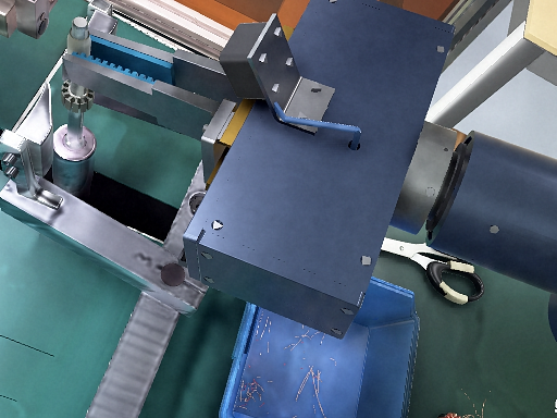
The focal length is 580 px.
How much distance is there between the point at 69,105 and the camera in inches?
12.65

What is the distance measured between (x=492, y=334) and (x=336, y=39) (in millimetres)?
324

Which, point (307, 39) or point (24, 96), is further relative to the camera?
point (24, 96)

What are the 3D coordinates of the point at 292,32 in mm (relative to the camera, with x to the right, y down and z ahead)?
(7, -87, 286)

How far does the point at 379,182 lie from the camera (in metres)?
0.242

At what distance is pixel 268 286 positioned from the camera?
9.16 inches

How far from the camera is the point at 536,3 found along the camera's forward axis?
739mm

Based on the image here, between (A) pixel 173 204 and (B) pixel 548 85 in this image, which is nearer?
(A) pixel 173 204

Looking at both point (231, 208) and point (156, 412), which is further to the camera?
point (156, 412)

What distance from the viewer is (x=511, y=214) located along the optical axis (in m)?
0.238

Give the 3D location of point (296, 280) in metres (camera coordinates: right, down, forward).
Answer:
(0.007, 0.027, 0.218)

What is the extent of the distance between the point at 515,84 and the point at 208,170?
1457 mm

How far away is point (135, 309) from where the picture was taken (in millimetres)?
356

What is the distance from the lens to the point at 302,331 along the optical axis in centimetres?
43.6

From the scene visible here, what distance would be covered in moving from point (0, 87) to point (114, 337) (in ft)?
0.671

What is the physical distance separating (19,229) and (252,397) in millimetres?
199

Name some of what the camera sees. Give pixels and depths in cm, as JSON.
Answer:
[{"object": "scissors", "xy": [458, 268], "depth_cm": 49.5}, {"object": "grey slotted core", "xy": [73, 102], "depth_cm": 31.9}]

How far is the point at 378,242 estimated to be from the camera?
0.228 meters
